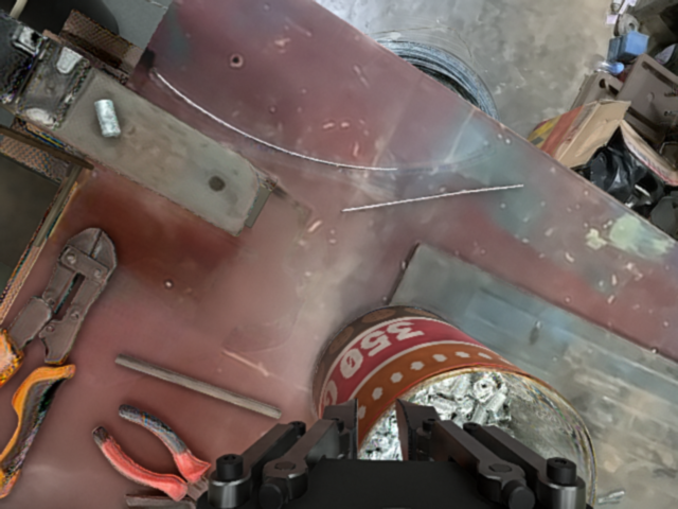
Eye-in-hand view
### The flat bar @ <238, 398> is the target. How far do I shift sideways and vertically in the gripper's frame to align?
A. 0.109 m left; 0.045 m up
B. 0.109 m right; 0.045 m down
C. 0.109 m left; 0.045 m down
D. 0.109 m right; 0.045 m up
C

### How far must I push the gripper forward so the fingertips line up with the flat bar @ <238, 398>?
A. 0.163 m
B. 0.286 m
A

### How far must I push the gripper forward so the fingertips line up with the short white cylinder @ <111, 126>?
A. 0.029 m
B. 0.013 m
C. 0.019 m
A

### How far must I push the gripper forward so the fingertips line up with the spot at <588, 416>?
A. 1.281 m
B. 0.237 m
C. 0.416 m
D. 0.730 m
B

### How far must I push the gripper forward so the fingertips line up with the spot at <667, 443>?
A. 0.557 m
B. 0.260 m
B

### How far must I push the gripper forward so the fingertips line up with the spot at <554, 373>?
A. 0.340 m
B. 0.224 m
B

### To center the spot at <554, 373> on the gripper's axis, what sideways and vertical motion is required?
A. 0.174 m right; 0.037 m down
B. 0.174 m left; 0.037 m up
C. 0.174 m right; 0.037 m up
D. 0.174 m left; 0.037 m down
A

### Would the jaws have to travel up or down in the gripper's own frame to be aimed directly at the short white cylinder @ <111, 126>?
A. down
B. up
B

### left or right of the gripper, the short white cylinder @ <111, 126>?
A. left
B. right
A

